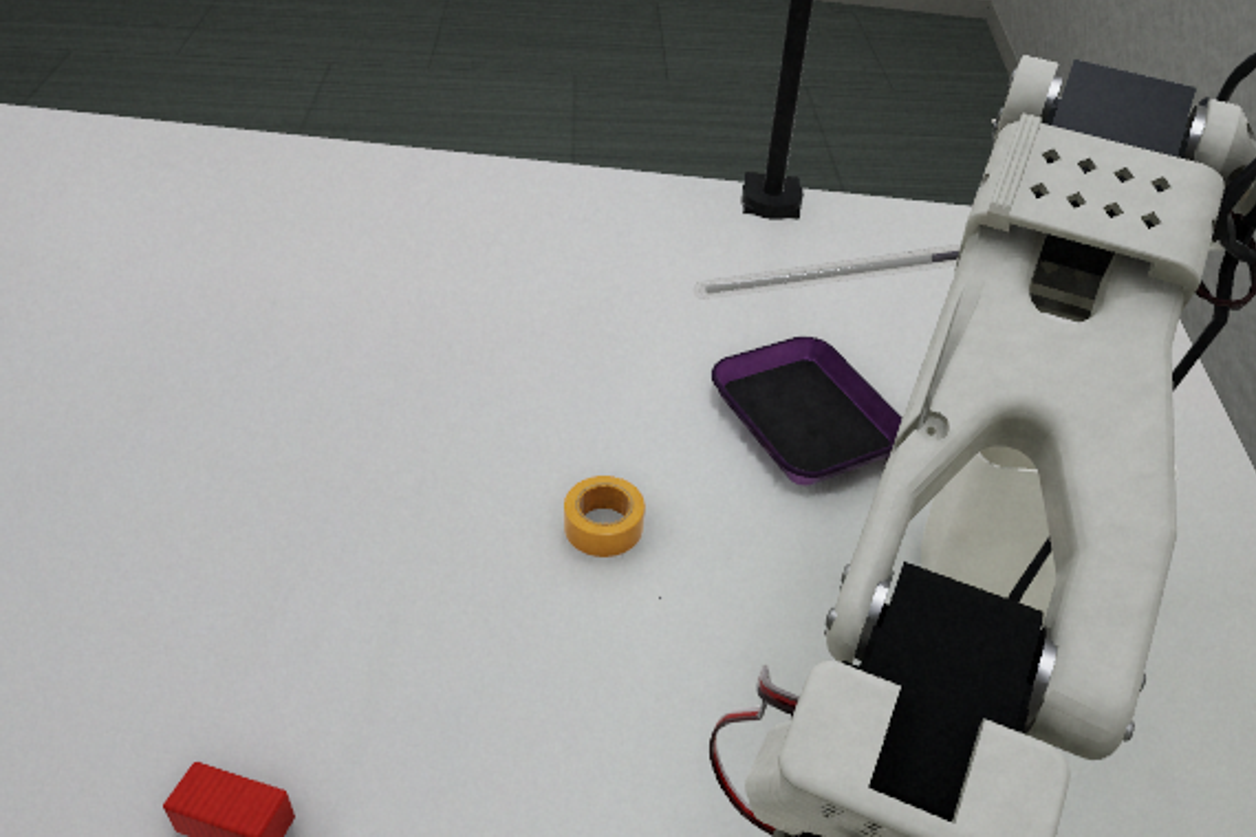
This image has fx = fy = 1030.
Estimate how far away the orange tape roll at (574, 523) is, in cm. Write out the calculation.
True span ≈ 4.4 cm
Edges: (604, 475), (604, 557)
Span in pixels = 557 − 475 = 82 px
Distance = focal length × true span ÷ span in pixels = 1030 × 4.4 ÷ 82 = 55.3 cm
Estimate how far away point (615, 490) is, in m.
0.540
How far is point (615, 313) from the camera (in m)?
0.682
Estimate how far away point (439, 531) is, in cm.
52.9
